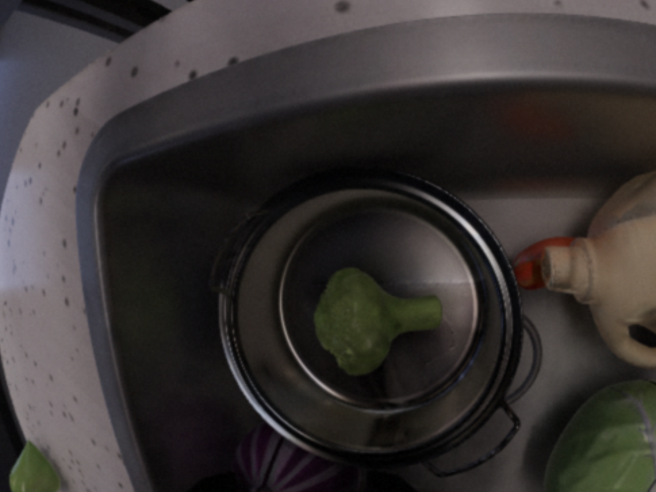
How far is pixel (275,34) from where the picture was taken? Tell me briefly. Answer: Pixel (275,34) sits 6.5 cm from the camera.
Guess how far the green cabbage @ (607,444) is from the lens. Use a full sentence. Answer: In this image, the depth of the green cabbage @ (607,444) is roughly 6.4 cm.
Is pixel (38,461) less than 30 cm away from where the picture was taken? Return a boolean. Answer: True
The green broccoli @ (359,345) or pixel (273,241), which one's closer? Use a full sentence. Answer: The nearer to the camera, of pixel (273,241) and the green broccoli @ (359,345), is the green broccoli @ (359,345).
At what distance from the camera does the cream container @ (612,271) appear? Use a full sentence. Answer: Seen from the camera, the cream container @ (612,271) lies at a depth of 7.1 cm.
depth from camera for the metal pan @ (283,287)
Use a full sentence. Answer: From where the picture was taken, the metal pan @ (283,287) is about 14.1 cm away.
